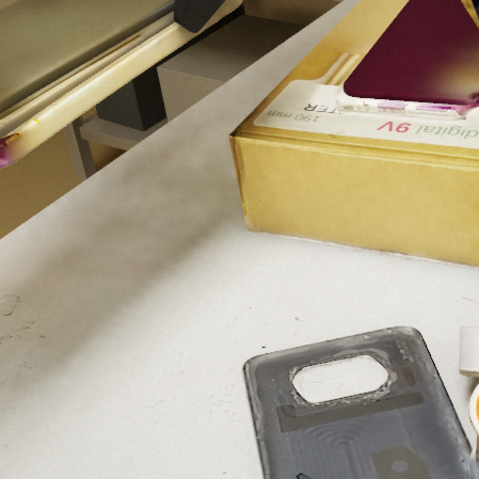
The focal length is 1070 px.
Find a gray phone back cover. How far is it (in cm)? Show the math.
Pixel: (369, 447)
Edge pixels: (258, 457), (458, 416)
Size in pixels = √((458 - 258)² + (457 - 416)²) = 204 px
True size ≈ 7.9 cm
Distance = focal length × true size / size in pixels = 1070 × 7.9 / 204 = 41.4 cm
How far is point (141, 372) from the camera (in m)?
0.47
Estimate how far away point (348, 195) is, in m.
0.50
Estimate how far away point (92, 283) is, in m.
0.53
